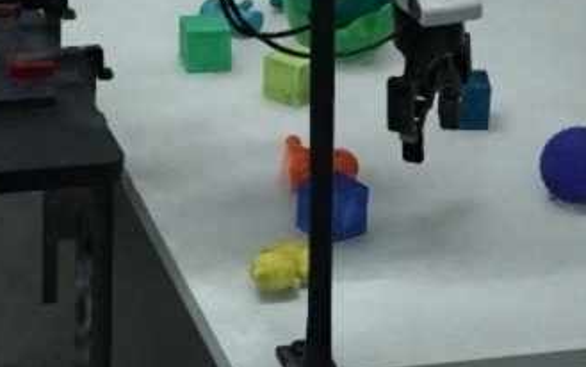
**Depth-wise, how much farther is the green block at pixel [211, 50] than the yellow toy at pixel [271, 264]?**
0.54 meters

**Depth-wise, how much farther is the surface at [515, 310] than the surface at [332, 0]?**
0.34 meters

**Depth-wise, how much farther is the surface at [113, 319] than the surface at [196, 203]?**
0.98 meters

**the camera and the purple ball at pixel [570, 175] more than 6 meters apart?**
no

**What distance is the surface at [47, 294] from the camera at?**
3.02 meters

